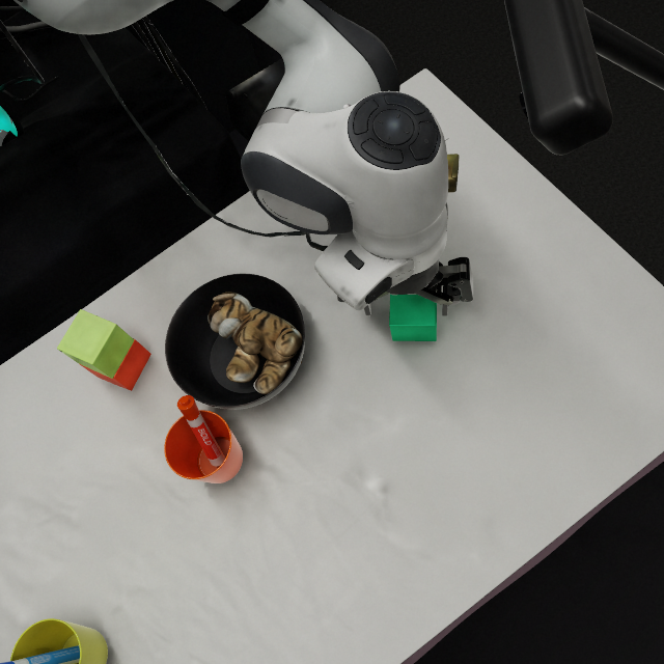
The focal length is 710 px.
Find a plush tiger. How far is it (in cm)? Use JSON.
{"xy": [277, 344], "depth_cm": 81.4}
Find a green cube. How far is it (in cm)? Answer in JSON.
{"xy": [110, 341], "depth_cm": 82.8}
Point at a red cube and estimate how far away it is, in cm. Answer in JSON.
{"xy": [137, 354], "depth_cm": 89.2}
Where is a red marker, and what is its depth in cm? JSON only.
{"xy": [215, 451], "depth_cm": 82.5}
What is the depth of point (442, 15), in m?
2.322
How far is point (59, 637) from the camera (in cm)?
78.9
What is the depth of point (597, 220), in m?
1.967
